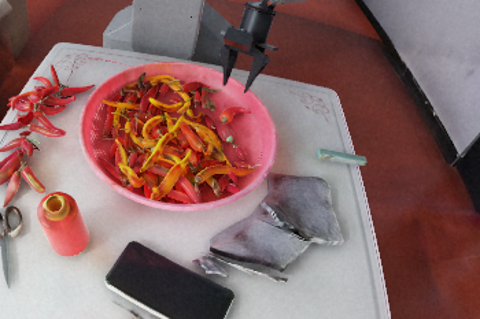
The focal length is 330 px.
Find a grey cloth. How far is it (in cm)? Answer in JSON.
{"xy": [281, 210], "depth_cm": 53.9}
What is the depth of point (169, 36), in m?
0.866
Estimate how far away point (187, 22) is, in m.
0.837
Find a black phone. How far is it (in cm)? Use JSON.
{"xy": [163, 293], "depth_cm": 41.0}
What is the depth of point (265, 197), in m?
0.569
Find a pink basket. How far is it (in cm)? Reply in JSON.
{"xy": [258, 151], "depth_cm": 63.1}
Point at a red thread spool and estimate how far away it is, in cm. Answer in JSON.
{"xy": [62, 214], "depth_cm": 36.3}
